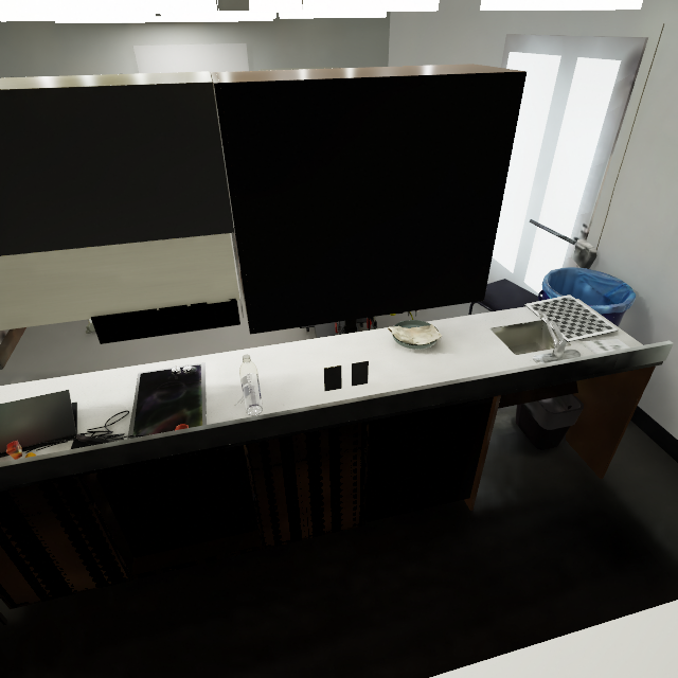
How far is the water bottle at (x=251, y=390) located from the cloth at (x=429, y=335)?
I get 1.00 meters.

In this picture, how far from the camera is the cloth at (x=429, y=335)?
The camera is 2.41 meters from the cloth at (x=429, y=335).

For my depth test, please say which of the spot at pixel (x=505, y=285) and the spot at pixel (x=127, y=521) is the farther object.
I'd go with the spot at pixel (x=505, y=285).

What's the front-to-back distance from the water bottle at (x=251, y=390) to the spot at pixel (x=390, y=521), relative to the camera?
About 0.63 meters.

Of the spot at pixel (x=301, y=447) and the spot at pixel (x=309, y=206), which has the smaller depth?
The spot at pixel (x=309, y=206) is nearer the lens.

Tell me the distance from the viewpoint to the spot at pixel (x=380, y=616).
It's 2.12 meters away.

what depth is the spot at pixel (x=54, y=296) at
It's 1.36 meters away.

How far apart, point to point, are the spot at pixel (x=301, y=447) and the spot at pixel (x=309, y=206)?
roughly 1.05 meters

